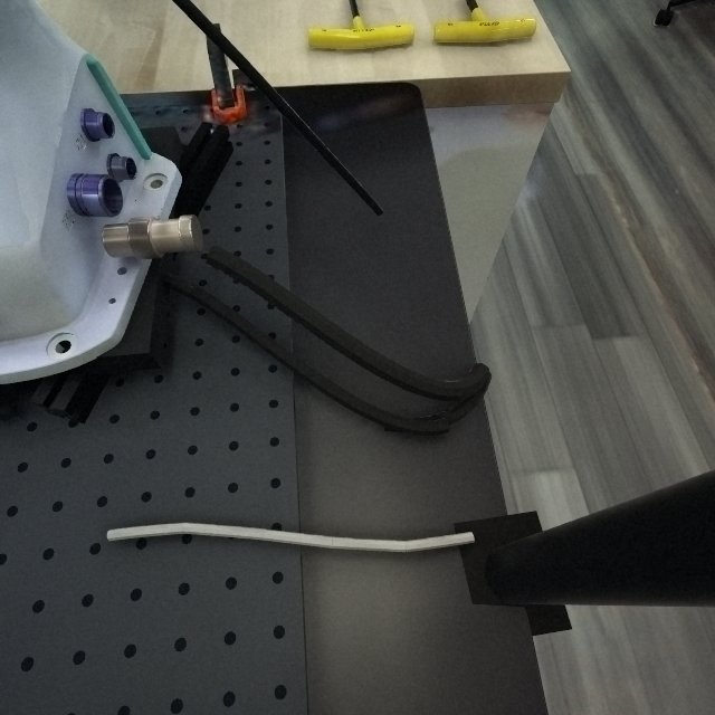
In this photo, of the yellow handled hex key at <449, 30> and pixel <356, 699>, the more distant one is the yellow handled hex key at <449, 30>.
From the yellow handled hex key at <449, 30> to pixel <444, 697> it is 25.7 inches.
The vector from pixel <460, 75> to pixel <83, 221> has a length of 18.3 inches.
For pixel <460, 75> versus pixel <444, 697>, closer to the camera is pixel <444, 697>.
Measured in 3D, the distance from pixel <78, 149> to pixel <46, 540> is 8.6 inches.
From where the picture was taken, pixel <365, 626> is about 9.6 inches away.
